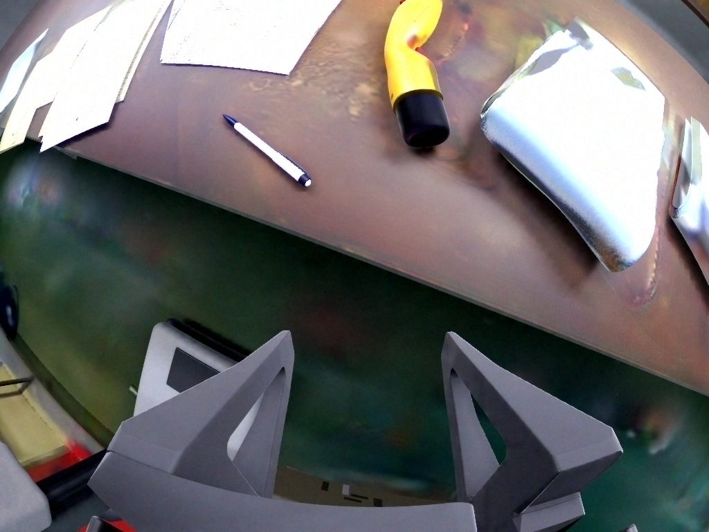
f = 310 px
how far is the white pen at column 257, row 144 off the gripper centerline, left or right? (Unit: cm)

10.5 to the left

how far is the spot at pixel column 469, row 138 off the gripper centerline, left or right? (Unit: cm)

9.9 to the right

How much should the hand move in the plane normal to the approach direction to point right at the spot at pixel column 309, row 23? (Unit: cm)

7.3 to the left; 20.8 up

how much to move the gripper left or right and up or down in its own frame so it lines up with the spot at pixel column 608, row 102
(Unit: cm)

24.9 to the right; 13.4 up

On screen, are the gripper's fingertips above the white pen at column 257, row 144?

no

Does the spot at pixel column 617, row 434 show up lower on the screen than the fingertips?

yes

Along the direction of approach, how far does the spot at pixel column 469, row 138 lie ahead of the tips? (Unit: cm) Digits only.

21.1

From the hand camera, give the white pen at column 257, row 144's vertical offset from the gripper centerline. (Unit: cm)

5.9 up

